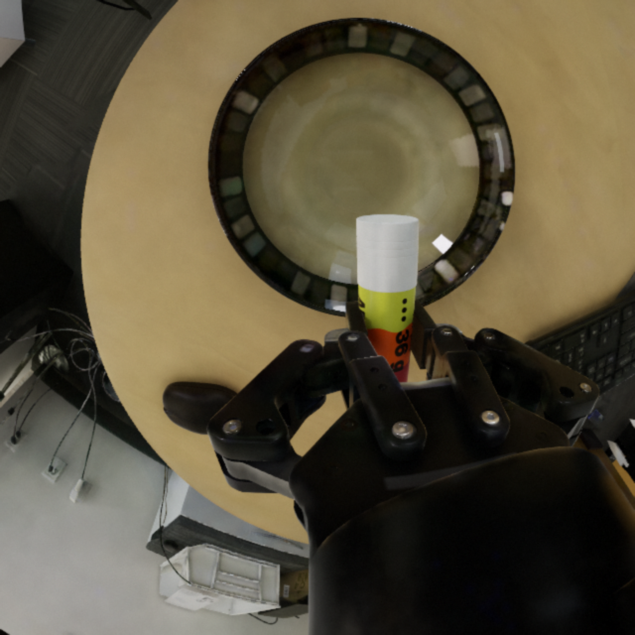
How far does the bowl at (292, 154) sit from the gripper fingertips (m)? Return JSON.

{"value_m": 0.135}

